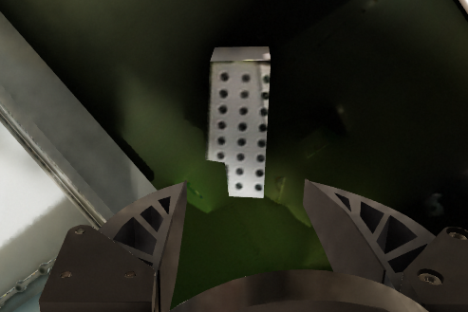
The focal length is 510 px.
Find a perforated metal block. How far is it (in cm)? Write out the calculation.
Pixel: (250, 100)
Opposite edges: (233, 196), (241, 46)
Size in pixels = sqrt((241 - 233)**2 + (196 - 46)**2) = 150 px
Real size ~ 7.8 cm
Distance from the camera = focal length * real size / size in pixels = 510 * 7.8 / 150 = 26.5 cm
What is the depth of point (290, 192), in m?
0.30
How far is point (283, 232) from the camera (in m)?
0.31
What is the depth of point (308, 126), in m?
0.29
